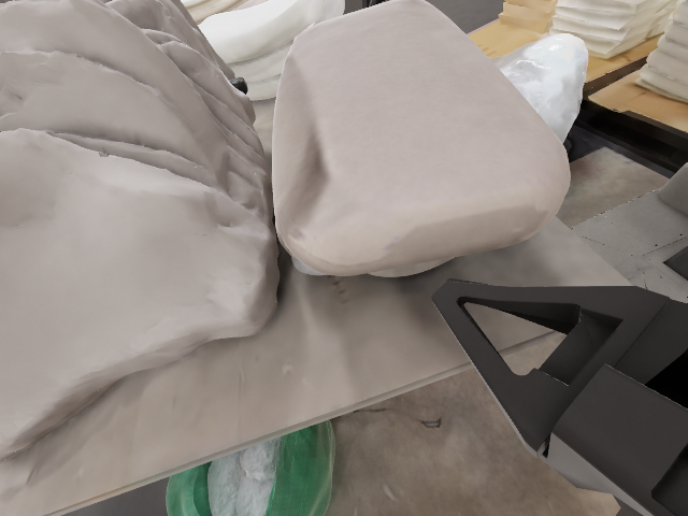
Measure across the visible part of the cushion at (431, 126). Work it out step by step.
Actual span ≈ 19.9 cm
Edges: (272, 156), (533, 108)
Apparent span = √((533 - 272)² + (156 - 108)²) = 265 px
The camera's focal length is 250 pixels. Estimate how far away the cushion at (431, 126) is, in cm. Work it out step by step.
Depth = focal length × actual span / apparent span = 250 × 19.9 / 265 = 18.8 cm
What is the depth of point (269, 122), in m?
0.67
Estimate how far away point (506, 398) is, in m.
0.09
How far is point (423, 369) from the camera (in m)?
0.25
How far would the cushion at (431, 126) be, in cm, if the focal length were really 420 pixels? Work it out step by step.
Depth = focal length × actual span / apparent span = 420 × 19.9 / 265 = 31.5 cm
